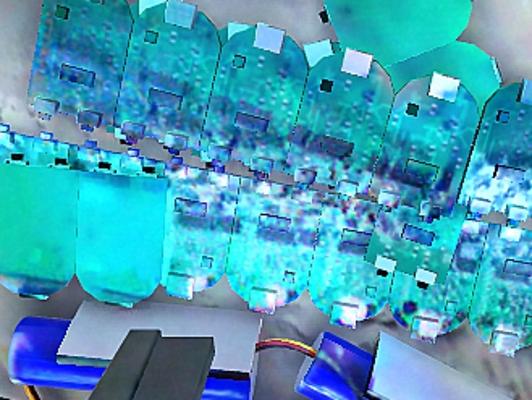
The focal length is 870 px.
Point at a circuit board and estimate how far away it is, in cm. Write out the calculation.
Location: (251, 93)
Edges: (37, 39), (468, 155)
Span in pixels = √((468 - 37)² + (155 - 39)²) = 446 px
True span ≈ 12.1 cm
Depth = focal length × true span / span in pixels = 870 × 12.1 / 446 = 23.6 cm
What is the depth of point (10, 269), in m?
0.247
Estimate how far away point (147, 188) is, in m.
0.244
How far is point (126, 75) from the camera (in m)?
0.238
